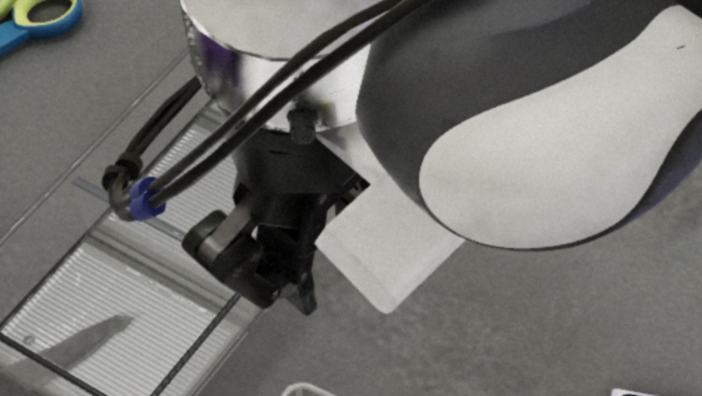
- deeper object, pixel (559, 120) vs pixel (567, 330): pixel (567, 330)
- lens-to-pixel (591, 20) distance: 40.4 cm
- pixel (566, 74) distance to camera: 41.4 cm
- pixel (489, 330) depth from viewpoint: 87.9 cm
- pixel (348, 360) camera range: 86.4 cm
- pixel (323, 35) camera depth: 44.8 cm
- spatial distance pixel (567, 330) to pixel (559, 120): 47.1 cm
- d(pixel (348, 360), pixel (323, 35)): 43.8 cm
